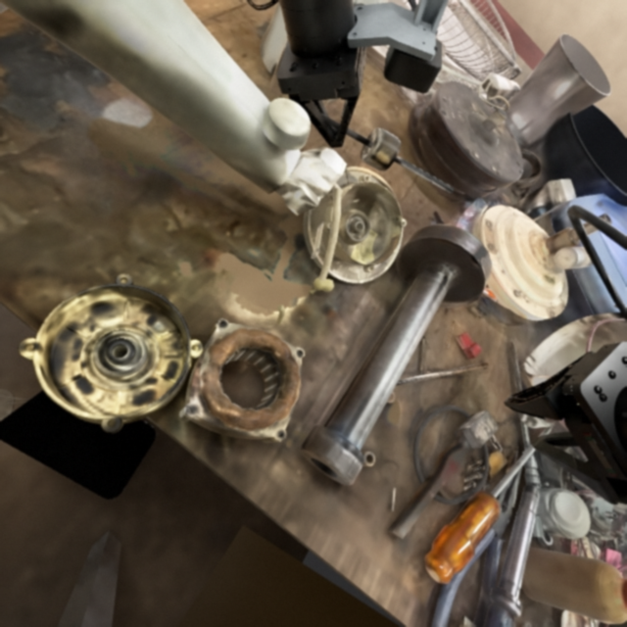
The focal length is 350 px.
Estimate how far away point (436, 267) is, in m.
0.378
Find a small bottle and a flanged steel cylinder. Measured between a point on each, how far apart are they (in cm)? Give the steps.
Small bottle: pixel (593, 579), depth ≈ 29.7 cm
Flanged steel cylinder: pixel (462, 261), depth ≈ 36.2 cm
Difference across the image ≈ 28.8 cm
Depth difference = 36.2 − 29.7 = 6.5 cm
Total distance = √(difference across the image² + depth difference²) = √(28.8² + 6.5²) = 29.5 cm
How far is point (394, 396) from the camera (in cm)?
35.7
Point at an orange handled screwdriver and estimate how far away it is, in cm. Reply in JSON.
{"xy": [474, 520], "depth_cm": 32.4}
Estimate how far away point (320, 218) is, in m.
0.358
